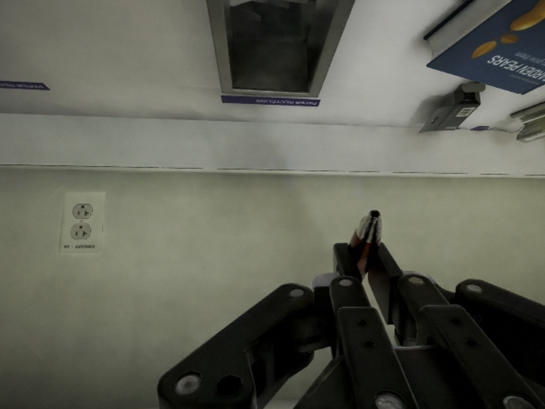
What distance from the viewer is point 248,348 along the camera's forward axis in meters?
0.09

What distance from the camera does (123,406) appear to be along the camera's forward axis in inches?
24.04

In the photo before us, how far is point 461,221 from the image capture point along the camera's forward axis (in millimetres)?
709

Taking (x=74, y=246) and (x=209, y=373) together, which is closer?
(x=209, y=373)

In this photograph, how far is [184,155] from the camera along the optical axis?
2.206 feet

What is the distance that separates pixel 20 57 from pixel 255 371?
578 millimetres

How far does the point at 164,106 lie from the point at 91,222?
25.8cm

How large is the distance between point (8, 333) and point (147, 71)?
514 millimetres

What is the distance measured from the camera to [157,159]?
0.67 m

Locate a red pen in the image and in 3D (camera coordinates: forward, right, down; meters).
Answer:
(363,252), at (0.141, 0.038, 0.020)

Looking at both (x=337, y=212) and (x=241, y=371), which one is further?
(x=337, y=212)

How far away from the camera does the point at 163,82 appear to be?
1.805 feet

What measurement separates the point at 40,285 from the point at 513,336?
28.93 inches

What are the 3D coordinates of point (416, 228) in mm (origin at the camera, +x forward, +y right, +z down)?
(700, 306, 51)

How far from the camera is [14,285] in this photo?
638 millimetres

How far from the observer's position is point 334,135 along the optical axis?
2.295 ft

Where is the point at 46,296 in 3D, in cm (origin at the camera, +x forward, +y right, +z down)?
(63.7, -40.4, 16.6)

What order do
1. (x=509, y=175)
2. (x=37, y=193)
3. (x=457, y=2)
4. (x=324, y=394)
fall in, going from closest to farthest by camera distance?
(x=324, y=394), (x=457, y=2), (x=37, y=193), (x=509, y=175)
